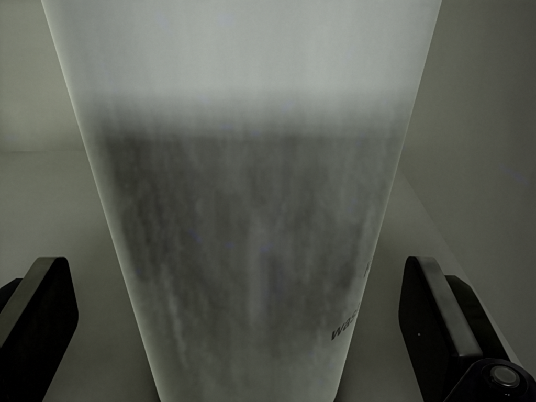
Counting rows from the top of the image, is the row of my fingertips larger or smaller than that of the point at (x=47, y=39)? Larger.
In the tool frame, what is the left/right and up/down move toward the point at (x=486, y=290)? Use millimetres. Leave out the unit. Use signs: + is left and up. (-92, -43)
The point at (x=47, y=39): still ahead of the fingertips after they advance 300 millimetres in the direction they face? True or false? False.
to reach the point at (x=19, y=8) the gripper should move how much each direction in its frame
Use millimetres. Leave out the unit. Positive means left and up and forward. (127, 41, 184)
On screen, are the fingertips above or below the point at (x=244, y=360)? Above.
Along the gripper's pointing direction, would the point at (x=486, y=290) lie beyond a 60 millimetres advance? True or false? False.
